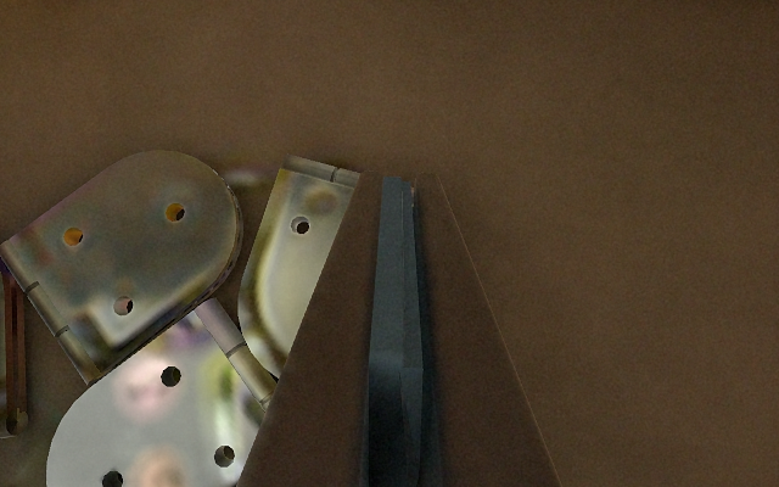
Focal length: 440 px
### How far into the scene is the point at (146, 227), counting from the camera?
About 8.6 cm.

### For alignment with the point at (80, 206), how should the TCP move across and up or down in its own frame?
6.2 cm to the left, 0.1 cm up.

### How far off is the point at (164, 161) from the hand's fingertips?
About 5.0 cm.

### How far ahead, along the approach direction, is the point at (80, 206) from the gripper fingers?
About 0.9 cm.

